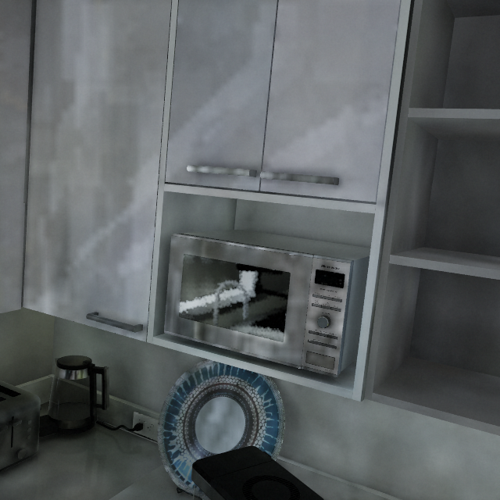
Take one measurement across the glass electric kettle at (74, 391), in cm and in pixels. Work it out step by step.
Real size ≈ 27.0 cm
Endpoints: (74, 355), (74, 434)
Size in the image = 434 - 355 = 79 px
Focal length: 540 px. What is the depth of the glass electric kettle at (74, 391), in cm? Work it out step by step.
Distance = focal length * real size / size in the image = 540 * 27.0 / 79 = 184.6 cm
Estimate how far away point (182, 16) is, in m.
1.305
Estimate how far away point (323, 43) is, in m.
1.138
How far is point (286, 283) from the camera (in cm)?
122.5
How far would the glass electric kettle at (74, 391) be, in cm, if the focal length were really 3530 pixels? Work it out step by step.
Distance = focal length * real size / size in the image = 3530 * 27.0 / 79 = 1206.5 cm
